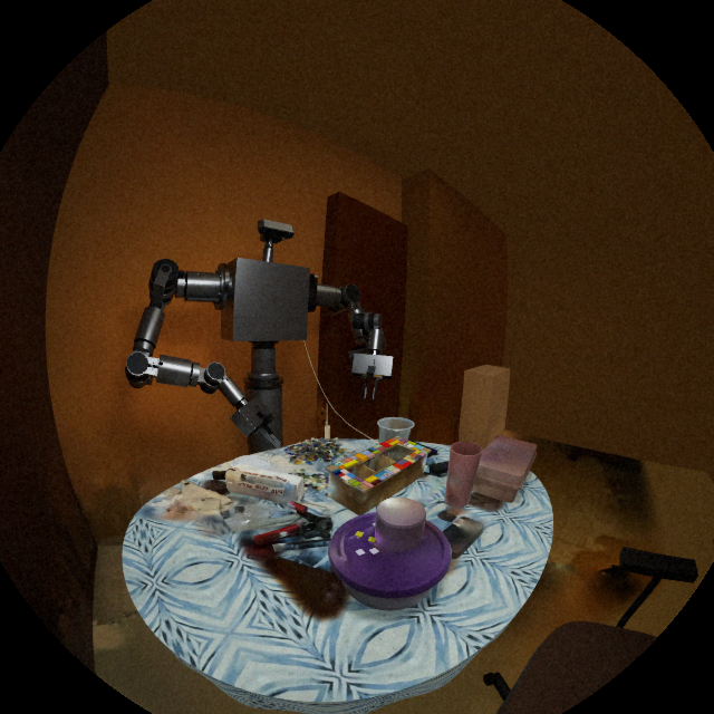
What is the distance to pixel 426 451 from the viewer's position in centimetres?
73.2

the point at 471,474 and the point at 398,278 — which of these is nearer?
the point at 471,474

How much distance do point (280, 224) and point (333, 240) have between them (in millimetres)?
616

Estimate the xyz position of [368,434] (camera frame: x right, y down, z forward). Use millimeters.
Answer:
(85, 560, 1996)

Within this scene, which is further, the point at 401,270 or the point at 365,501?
the point at 401,270

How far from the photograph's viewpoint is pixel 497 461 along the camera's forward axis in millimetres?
659

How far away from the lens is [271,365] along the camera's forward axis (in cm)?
108.3

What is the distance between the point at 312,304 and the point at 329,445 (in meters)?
0.570

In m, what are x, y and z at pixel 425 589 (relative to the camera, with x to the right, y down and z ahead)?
(0.096, 0.326, 0.295)

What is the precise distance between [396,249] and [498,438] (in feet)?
5.234

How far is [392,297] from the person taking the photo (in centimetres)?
201.0

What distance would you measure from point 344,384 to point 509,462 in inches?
47.69

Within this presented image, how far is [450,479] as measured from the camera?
59.5 cm

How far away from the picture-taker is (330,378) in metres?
1.662

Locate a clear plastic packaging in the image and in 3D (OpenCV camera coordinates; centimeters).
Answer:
(252, 514), at (-22.6, 34.1, 51.9)

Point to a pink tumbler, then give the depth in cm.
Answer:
[459,460], 57.2 cm

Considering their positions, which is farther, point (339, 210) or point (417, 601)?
point (339, 210)

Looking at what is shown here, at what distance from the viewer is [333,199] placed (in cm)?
156.1

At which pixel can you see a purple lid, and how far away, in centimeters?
[409,566], 34.3 centimeters

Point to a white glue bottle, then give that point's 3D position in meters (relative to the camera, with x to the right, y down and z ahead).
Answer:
(264, 479), at (-0.212, 0.281, 0.588)

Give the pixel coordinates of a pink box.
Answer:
(515, 463)

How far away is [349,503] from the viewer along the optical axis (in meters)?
0.588

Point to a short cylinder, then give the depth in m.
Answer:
[408, 527], 0.371 m
